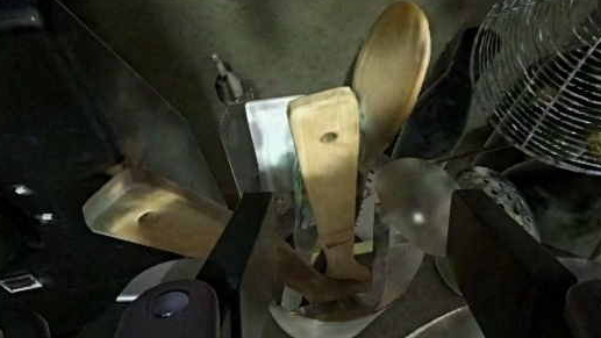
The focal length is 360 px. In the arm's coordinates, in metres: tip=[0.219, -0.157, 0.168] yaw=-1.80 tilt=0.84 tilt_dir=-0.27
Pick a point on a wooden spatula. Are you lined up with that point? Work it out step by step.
Wooden spatula: pixel (330, 139)
Where the gripper would land if lowered straight down: (324, 331)
Gap right in the image ≈ -0.007 m
Gap up in the image ≈ 0.048 m
Image right, in the arm's axes = (cos(yaw), sin(yaw)) = (cos(-1.80), sin(-1.80)) = (-0.227, -0.974)
Image up, in the arm's axes = (-sin(yaw), cos(yaw)) = (0.974, -0.227)
Move = gap right * image right + gap up * image up = -0.007 * (-0.227, -0.974) + 0.048 * (0.974, -0.227) = (0.048, -0.004) m
Target = tip + move = (0.219, -0.157) + (0.048, -0.004) = (0.267, -0.161) m
Length of the move = sqrt(0.048^2 + (-0.004)^2) = 0.048 m
Lined up (within 0.02 m)? 0.048 >= 0.02, so no
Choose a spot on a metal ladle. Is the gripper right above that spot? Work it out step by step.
Metal ladle: pixel (408, 201)
Where the gripper would land if lowered straight down: (324, 331)
Gap right in the image ≈ 0.032 m
Gap up in the image ≈ 0.037 m
Image right, in the arm's axes = (cos(yaw), sin(yaw)) = (cos(-1.80), sin(-1.80)) = (-0.227, -0.974)
Image up, in the arm's axes = (-sin(yaw), cos(yaw)) = (0.974, -0.227)
Move = gap right * image right + gap up * image up = 0.032 * (-0.227, -0.974) + 0.037 * (0.974, -0.227) = (0.029, -0.040) m
Target = tip + move = (0.219, -0.157) + (0.029, -0.040) = (0.248, -0.197) m
Length of the move = sqrt(0.029^2 + (-0.040)^2) = 0.049 m
Lined up (within 0.02 m)? 0.049 >= 0.02, so no
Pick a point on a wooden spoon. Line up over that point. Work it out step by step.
Wooden spoon: pixel (391, 85)
Where the gripper would land if lowered straight down: (324, 331)
Gap right in the image ≈ 0.024 m
Gap up in the image ≈ 0.090 m
Image right, in the arm's axes = (cos(yaw), sin(yaw)) = (cos(-1.80), sin(-1.80)) = (-0.227, -0.974)
Image up, in the arm's axes = (-sin(yaw), cos(yaw)) = (0.974, -0.227)
Move = gap right * image right + gap up * image up = 0.024 * (-0.227, -0.974) + 0.090 * (0.974, -0.227) = (0.082, -0.044) m
Target = tip + move = (0.219, -0.157) + (0.082, -0.044) = (0.301, -0.201) m
Length of the move = sqrt(0.082^2 + (-0.044)^2) = 0.093 m
Lined up already (within 0.02 m)? 0.093 >= 0.02, so no
